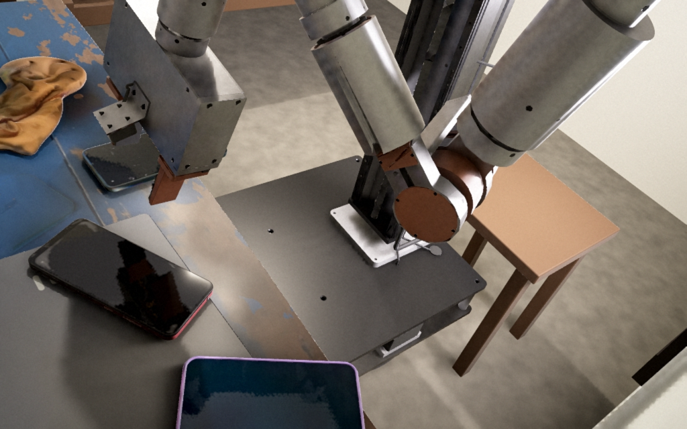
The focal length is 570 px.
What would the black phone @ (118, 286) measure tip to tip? about 16.7 cm
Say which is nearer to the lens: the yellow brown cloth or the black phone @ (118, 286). the black phone
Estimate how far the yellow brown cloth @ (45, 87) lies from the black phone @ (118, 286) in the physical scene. about 35.1 cm
